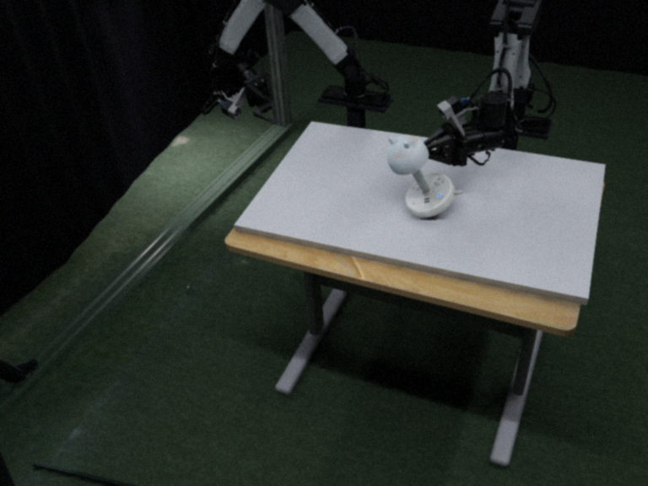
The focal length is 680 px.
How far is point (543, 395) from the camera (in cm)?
189.2
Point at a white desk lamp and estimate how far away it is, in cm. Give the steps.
Pixel: (429, 203)
Endpoints: (390, 143), (443, 210)
Apparent span = √((443 − 390)² + (210 − 143)²) = 85 px
True span ≈ 20.3 cm
Depth = focal length × true span ÷ apparent span = 680 × 20.3 ÷ 85 = 162.4 cm
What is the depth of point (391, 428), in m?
1.839
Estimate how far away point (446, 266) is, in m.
1.457
